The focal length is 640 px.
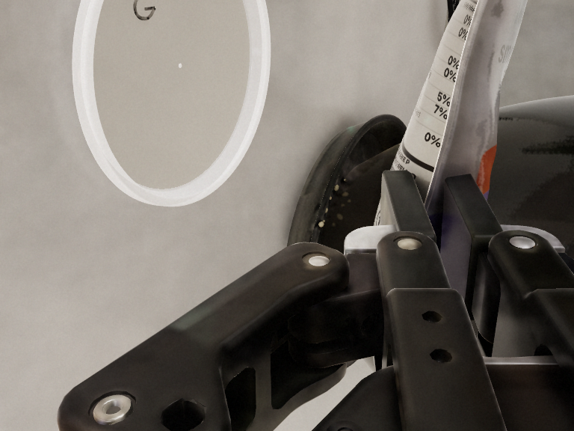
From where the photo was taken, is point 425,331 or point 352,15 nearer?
point 425,331

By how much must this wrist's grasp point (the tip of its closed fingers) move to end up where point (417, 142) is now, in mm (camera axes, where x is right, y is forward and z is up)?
(-3, -8, 15)

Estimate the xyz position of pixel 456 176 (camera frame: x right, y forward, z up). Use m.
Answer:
(0.042, 0.158, 0.010)

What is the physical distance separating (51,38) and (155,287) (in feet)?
0.386

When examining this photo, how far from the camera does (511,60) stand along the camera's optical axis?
0.576 m

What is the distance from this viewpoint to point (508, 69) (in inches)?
22.78

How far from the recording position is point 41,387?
237mm

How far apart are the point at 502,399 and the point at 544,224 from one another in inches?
8.85

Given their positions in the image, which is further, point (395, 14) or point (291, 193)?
point (395, 14)

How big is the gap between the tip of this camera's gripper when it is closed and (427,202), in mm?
14

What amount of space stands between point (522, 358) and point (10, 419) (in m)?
0.194

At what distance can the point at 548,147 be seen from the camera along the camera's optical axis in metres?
0.315

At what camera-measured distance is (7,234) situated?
210 millimetres

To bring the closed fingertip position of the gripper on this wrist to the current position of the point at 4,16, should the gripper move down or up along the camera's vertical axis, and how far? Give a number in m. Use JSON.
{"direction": "up", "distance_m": 0.057}

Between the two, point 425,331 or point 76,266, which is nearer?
point 425,331

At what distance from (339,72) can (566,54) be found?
26.7cm

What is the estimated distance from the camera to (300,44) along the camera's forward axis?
1.135ft

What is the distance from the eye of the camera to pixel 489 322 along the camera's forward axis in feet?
0.417

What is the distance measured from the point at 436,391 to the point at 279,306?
34 mm

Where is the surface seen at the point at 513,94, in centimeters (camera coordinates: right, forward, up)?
(20.7, 58.1, 11.0)

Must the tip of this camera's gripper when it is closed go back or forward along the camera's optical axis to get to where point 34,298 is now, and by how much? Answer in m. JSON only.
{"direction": "forward", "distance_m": 0.057}

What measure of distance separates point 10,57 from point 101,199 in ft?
0.211

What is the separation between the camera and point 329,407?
1.645 ft

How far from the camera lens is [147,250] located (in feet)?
0.894

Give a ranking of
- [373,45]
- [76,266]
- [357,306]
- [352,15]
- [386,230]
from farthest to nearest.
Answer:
[373,45]
[352,15]
[76,266]
[386,230]
[357,306]

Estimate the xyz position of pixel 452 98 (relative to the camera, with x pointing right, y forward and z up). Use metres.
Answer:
(0.037, 0.143, 0.026)

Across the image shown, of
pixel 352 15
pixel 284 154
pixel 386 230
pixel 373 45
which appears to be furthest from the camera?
pixel 373 45
